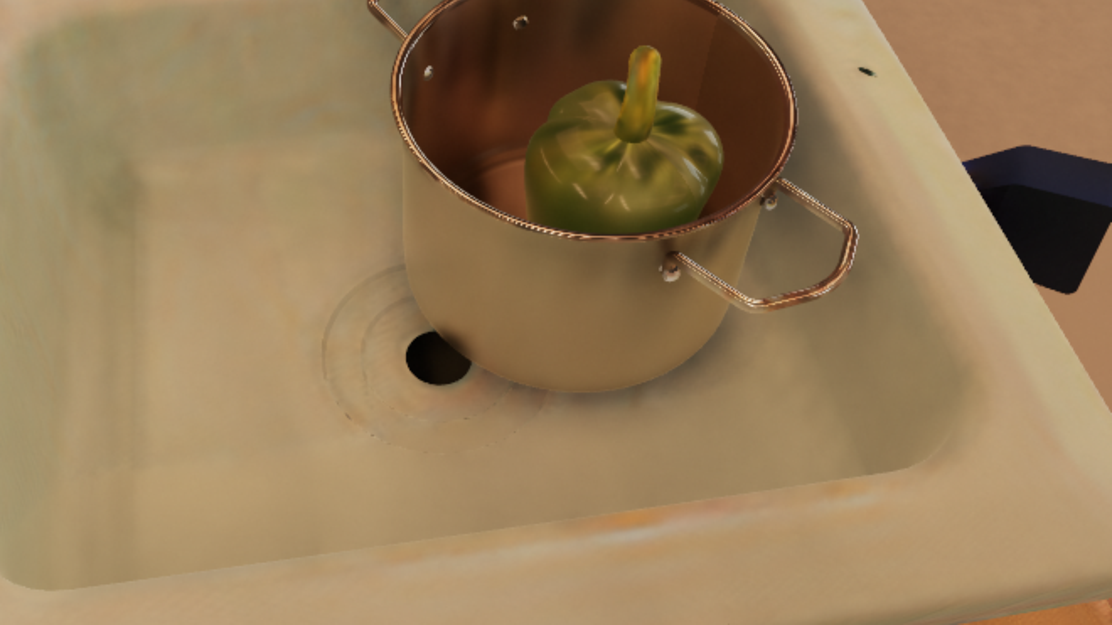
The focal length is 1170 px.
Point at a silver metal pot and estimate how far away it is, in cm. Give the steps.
Location: (516, 307)
Opposite edges: (402, 187), (796, 128)
Size in pixels = sqrt((796 - 402)^2 + (187 - 128)^2) = 398 px
Physical size: about 9.3 cm
Distance = focal length * physical size / size in pixels = 1170 * 9.3 / 398 = 27.3 cm
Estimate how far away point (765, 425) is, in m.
0.297
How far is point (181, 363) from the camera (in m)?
0.305
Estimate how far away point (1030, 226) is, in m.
0.336
